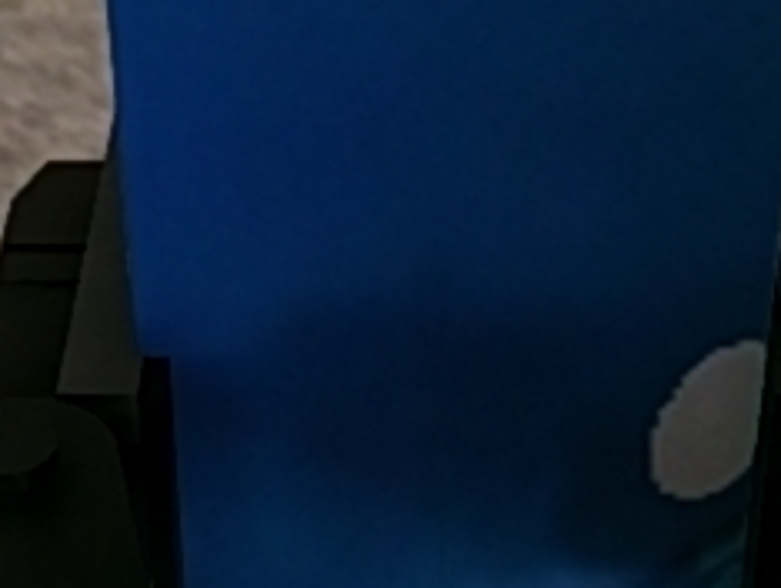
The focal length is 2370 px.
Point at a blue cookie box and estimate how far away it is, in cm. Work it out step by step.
Location: (395, 489)
Edges: (123, 202), (780, 250)
Size in pixels = sqrt((780 - 123)**2 + (250 - 202)**2) = 659 px
Physical size ~ 4.0 cm
Depth = focal length * physical size / size in pixels = 2370 * 4.0 / 659 = 14.4 cm
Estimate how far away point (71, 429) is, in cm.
14.1
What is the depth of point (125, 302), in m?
0.153
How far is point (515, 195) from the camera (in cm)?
14.1
